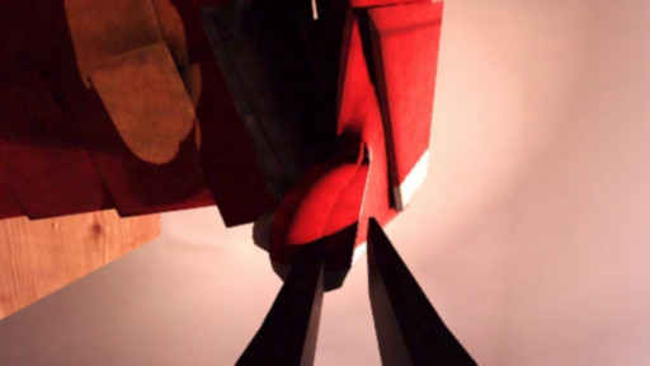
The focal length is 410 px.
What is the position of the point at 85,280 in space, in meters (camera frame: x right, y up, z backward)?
(-0.491, -0.199, -0.849)

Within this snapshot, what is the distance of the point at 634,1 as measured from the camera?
0.55 m

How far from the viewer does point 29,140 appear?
22.2cm

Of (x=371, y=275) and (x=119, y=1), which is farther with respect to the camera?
(x=119, y=1)

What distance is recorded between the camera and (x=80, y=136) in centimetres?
21.6

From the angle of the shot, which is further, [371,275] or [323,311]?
[323,311]

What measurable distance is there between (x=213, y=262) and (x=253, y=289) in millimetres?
89

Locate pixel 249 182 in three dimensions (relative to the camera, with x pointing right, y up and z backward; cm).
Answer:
(-3.6, 0.0, -19.5)

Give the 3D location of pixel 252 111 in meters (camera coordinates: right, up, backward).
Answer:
(-0.021, 0.021, -0.122)

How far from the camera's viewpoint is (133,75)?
0.624 feet

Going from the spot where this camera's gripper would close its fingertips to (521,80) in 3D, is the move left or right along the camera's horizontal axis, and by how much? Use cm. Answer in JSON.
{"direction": "right", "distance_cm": 27.9}

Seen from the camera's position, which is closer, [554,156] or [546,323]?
[554,156]

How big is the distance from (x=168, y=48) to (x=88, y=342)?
92.0 centimetres

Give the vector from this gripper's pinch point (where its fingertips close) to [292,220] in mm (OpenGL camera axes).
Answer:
(-14, 5, 15)

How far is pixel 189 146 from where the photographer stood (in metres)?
0.20

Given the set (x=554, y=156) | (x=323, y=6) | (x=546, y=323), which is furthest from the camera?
(x=546, y=323)

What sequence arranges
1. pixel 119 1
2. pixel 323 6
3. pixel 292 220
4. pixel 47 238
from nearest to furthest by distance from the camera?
1. pixel 292 220
2. pixel 323 6
3. pixel 119 1
4. pixel 47 238

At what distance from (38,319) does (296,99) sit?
102.3 centimetres

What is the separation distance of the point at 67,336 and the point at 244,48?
39.37 inches

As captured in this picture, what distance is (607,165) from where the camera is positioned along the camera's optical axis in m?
0.60

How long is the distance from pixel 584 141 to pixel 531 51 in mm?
153

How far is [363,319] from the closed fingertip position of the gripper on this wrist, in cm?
66.4

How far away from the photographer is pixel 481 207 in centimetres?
65.3

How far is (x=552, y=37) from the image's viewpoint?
1.906 ft

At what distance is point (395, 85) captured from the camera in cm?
12.3

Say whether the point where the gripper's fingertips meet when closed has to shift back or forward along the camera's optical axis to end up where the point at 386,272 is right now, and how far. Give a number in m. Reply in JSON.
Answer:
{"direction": "back", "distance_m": 0.022}

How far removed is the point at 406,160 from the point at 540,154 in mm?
557
